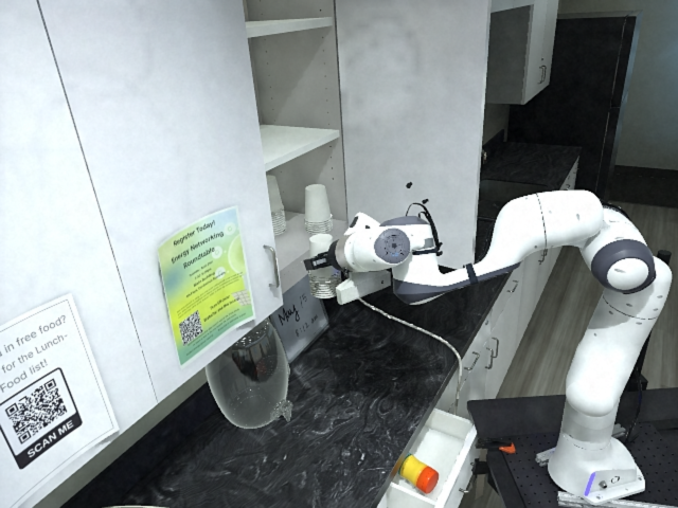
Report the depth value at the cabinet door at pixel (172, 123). The image puts the cabinet door at pixel (172, 123) at a depth of 88 cm.
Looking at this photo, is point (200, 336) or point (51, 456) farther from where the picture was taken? Looking at point (200, 336) and point (51, 456), the one further back is point (200, 336).
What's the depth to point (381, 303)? The scene depth at point (381, 303) is 209 cm.
